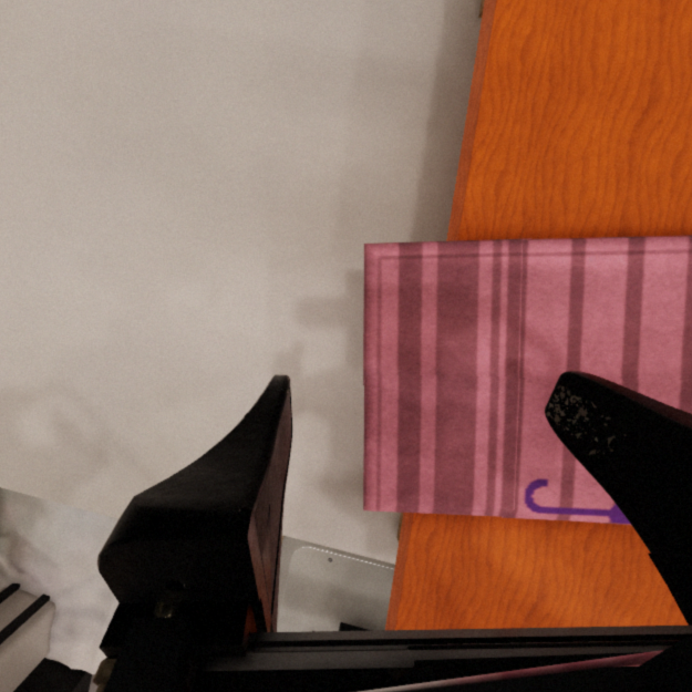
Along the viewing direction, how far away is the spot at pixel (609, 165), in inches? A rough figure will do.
Close to 7 inches.
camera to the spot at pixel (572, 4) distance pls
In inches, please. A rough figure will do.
About 7 inches from the camera.
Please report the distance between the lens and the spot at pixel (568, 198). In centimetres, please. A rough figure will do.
It's about 17 centimetres away.
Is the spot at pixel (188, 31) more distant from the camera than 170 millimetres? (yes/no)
Yes
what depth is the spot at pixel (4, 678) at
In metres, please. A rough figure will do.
The spot at pixel (4, 678) sits about 0.45 metres away.
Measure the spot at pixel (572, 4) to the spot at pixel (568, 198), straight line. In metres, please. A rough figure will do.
Estimated: 0.09 metres.
